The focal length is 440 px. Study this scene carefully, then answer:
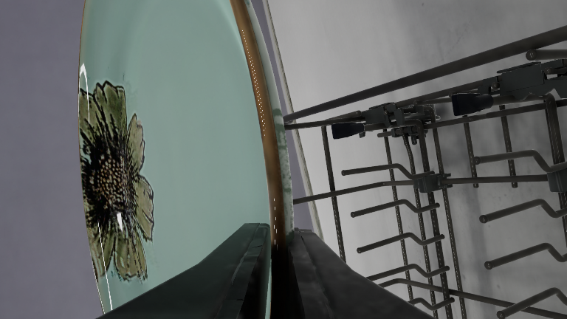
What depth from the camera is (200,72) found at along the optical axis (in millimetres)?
148

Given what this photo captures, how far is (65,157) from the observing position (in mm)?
494

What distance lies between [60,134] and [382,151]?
1.167ft

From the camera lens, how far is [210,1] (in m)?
0.136

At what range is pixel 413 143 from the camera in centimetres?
36.4

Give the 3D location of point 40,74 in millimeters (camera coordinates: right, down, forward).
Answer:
(-274, -96, 500)

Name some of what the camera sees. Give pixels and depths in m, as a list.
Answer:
- grey wire dish rack (520, 86): 0.234 m

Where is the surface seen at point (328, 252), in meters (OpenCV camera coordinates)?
(0.008, 0.017, 0.082)

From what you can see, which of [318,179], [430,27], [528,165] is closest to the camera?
[528,165]

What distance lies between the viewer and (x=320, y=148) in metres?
0.552

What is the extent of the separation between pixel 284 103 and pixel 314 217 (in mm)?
169

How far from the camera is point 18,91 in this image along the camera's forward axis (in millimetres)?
486

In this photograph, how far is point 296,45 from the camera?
0.569 meters

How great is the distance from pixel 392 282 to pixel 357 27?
10.12 inches

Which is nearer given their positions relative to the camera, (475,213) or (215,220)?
(215,220)

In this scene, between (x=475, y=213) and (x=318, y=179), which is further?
(x=318, y=179)

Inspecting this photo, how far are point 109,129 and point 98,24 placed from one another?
0.055 meters

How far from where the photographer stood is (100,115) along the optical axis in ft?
0.783
